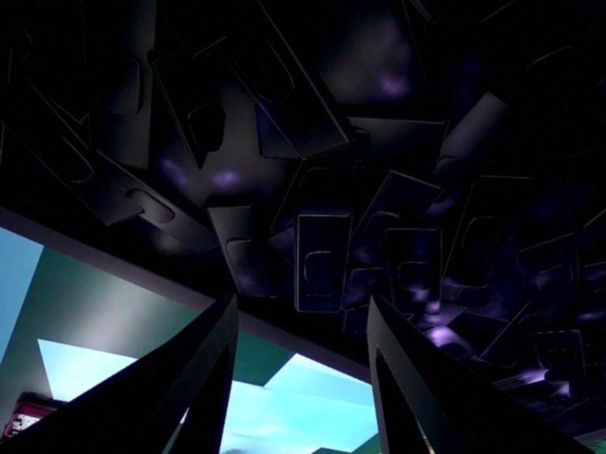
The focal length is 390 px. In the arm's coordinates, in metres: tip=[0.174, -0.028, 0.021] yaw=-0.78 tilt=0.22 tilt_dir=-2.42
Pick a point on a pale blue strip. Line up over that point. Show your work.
Pale blue strip: pixel (312, 422)
Spot straight below the gripper: (304, 283)
Error right in the picture ~ 0.007 m
Error up in the picture ~ -0.217 m
Picture right, in the arm's axes = (cos(yaw), sin(yaw)) = (cos(-0.78), sin(-0.78)) = (0.711, -0.703)
Picture up, in the arm's axes = (-sin(yaw), cos(yaw)) = (0.703, 0.711)
Move = error right * picture right + error up * picture up = 0.007 * (0.711, -0.703) + (-0.217) * (0.703, 0.711) = (-0.148, -0.159) m
Goal = tip + move = (0.174, -0.028) + (-0.148, -0.159) = (0.026, -0.187) m
Distance to move = sqrt((-0.148)**2 + (-0.159)**2) = 0.217 m
Already lined up (within 0.02 m)? 0.217 >= 0.02, so no
